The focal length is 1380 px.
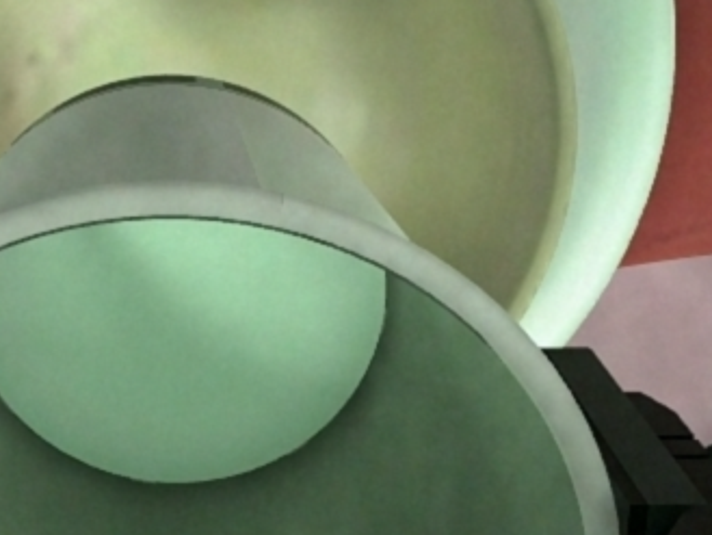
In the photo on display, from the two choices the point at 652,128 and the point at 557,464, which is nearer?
the point at 557,464

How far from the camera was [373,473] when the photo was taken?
6.90 inches

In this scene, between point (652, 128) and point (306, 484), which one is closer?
point (306, 484)

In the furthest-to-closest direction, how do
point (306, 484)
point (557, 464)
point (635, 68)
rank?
point (635, 68), point (306, 484), point (557, 464)

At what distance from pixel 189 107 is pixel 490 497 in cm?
5.3

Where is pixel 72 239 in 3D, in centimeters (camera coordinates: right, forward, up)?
(-3.7, 17.8, 0.4)

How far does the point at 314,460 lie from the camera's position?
187 millimetres

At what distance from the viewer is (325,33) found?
0.255 m

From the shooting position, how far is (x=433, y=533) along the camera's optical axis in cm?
15.7

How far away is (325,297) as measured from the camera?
0.184 m

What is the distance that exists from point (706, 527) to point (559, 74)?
0.114m

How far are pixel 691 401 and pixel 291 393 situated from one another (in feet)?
0.848

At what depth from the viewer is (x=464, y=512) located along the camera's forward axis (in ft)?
0.499

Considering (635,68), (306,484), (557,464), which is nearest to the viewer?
(557,464)

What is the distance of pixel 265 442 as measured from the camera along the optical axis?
0.626 feet

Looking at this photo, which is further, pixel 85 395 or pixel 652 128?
pixel 652 128

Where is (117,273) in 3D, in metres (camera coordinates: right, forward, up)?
(-0.031, 0.180, -0.001)

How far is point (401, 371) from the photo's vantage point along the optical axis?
178mm

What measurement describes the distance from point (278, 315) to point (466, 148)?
0.072 meters

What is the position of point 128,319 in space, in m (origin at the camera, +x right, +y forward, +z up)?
(-0.030, 0.183, -0.007)

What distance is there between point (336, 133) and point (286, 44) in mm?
19

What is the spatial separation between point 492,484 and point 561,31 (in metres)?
0.090

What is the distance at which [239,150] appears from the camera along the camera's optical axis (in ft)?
0.440
